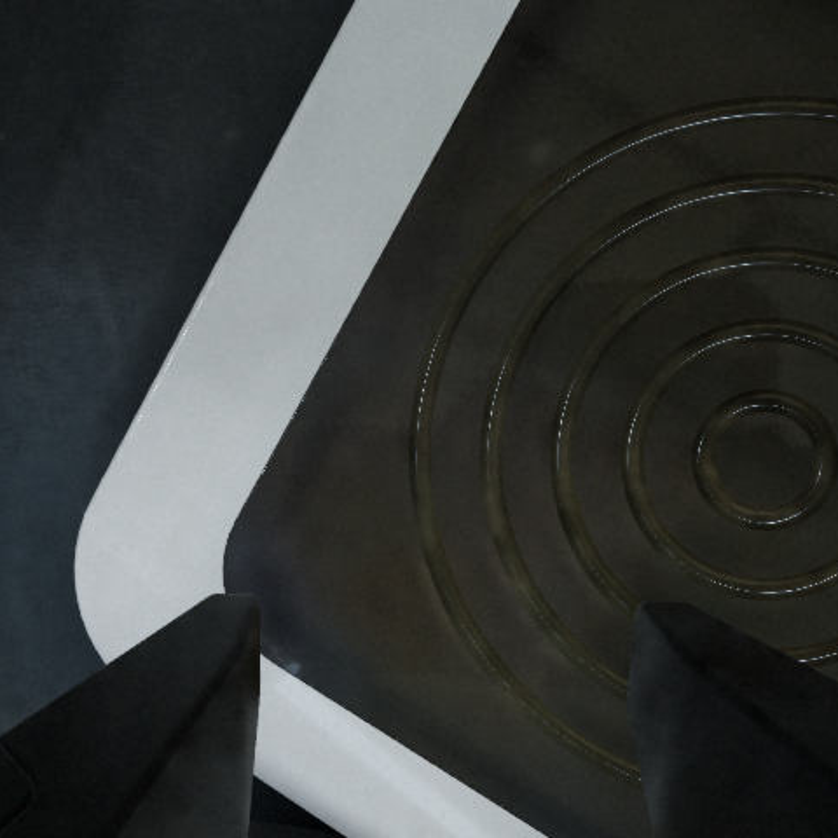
Query: pointing at the spot at pixel 770,112: required horizontal and vertical move
Tell me briefly.
Result: 4.5 cm right and 4.1 cm up, roughly.
Query: What's the horizontal offset of the spot at pixel 610,611 from the tool tip in this view? Tell me briefly.
Result: Looks like 2.5 cm right.
Query: How much approach distance remains between the fingertips and the spot at pixel 610,611? Tell me briefly.
Result: Approx. 5.1 cm.
Query: What's the remaining forward stroke to the spot at pixel 770,112? Tell me briefly.
Result: About 6.5 cm along the axis.
